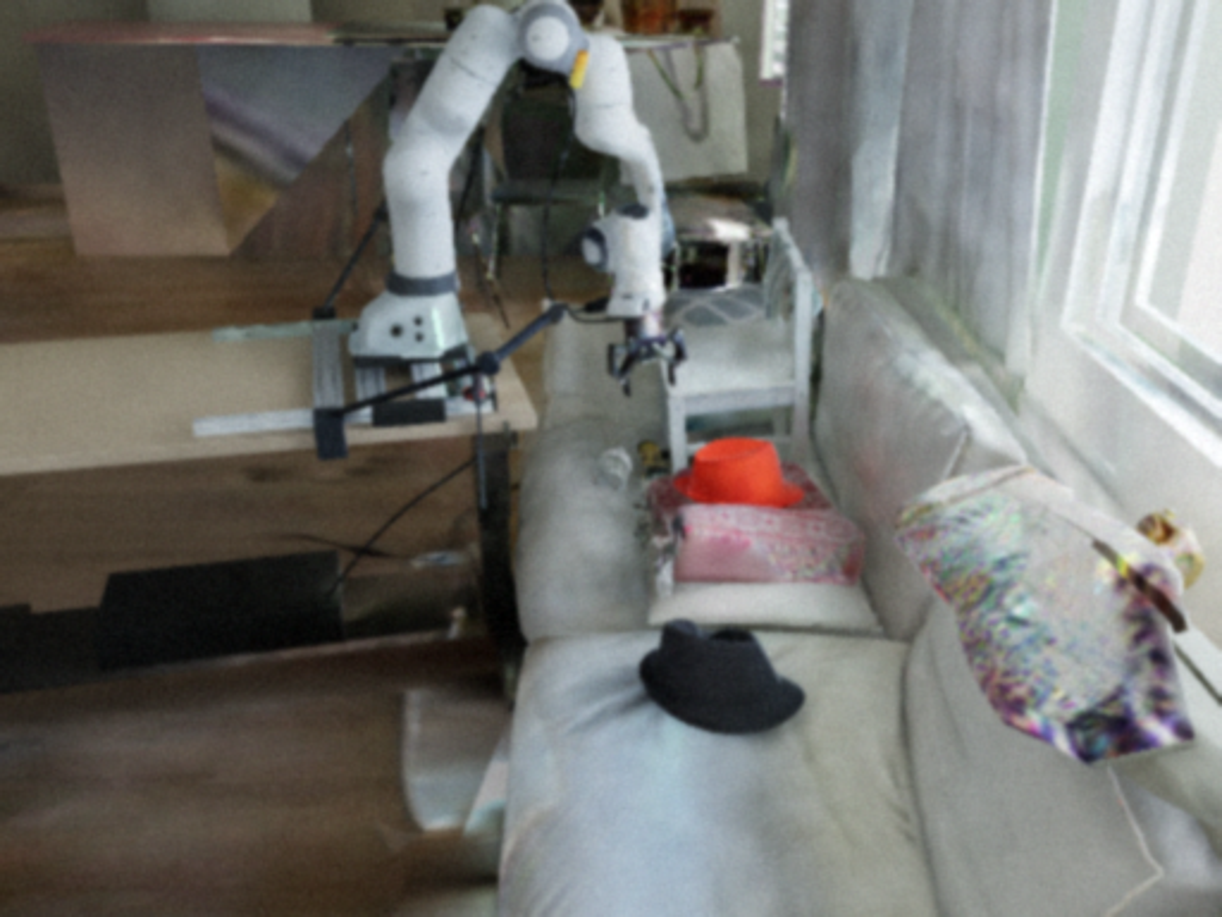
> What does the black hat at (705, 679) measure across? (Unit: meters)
Around 0.23 m
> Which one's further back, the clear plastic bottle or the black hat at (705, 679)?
The clear plastic bottle
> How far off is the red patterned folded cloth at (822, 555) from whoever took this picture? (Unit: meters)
Around 2.12 m
